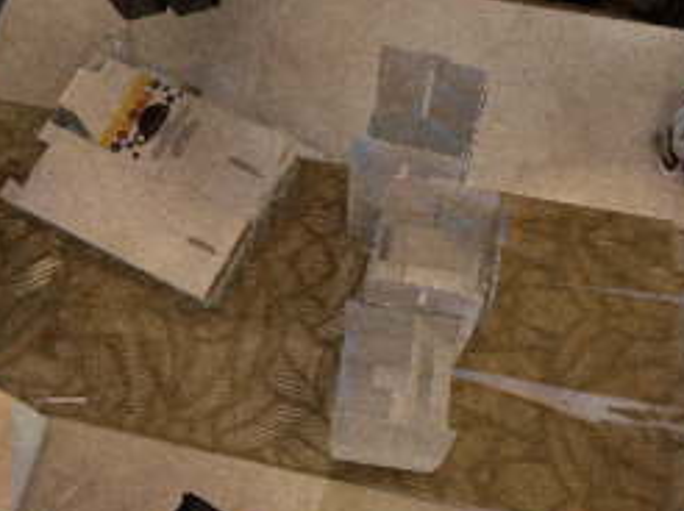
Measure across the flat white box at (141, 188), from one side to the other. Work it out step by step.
Physical size ≈ 19.8 cm
Opposite edges: (110, 252), (188, 94)
Size in the image = √((188 − 110)² + (252 − 94)²) = 176 px
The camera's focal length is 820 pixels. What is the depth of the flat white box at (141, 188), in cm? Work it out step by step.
Distance from the camera = focal length × physical size ÷ size in the image = 820 × 19.8 ÷ 176 = 92.2 cm
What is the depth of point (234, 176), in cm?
88.9
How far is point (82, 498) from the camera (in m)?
0.809
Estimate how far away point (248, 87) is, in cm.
97.7
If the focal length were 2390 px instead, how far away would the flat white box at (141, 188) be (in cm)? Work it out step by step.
Distance from the camera = focal length × physical size ÷ size in the image = 2390 × 19.8 ÷ 176 = 268.9 cm
